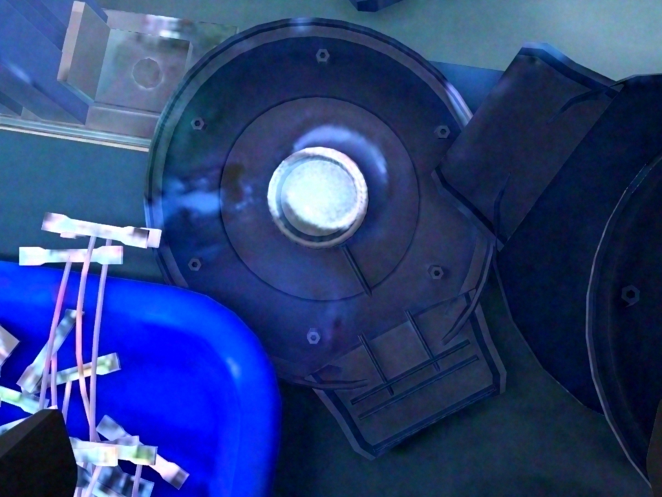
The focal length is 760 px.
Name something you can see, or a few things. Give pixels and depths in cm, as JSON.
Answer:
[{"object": "wired component", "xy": [96, 342], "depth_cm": 23.1}]

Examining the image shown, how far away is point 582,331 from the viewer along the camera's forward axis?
0.244 metres

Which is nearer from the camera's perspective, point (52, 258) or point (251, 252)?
point (52, 258)

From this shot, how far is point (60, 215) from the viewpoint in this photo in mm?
225

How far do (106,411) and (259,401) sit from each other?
0.067 meters

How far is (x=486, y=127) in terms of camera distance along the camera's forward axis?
0.745ft

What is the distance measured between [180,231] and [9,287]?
5.5 cm

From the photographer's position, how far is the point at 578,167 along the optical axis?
239mm

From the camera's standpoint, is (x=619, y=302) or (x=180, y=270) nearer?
(x=619, y=302)

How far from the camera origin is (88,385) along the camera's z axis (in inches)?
10.32

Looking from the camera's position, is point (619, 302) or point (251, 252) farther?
point (251, 252)

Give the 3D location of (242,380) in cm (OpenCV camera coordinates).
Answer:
(-2.6, 3.9, 22.7)

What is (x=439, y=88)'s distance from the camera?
0.237 m

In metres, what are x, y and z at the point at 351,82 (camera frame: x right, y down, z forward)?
(0.007, -0.054, 0.247)

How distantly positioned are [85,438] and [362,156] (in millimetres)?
135

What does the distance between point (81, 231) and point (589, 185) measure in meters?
0.159

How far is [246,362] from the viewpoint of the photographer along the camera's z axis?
22.7cm

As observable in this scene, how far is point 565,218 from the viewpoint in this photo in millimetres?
244
